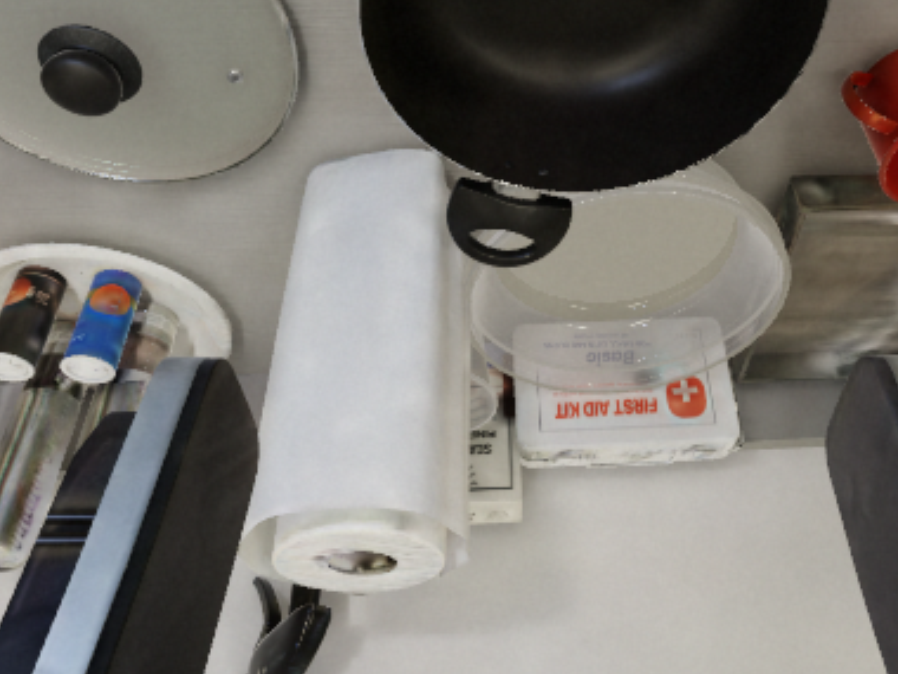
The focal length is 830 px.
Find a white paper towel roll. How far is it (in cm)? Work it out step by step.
Pixel: (388, 263)
Edge pixels: (352, 595), (356, 156)
Apparent size = √((356 - 352)² + (595 - 156)²) = 439 px
True size ≈ 30.5 cm
Distance from the camera = focal length × true size / apparent size = 830 × 30.5 / 439 = 57.7 cm
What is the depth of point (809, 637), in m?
0.711
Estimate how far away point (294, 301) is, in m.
0.554
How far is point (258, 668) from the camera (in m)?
0.642
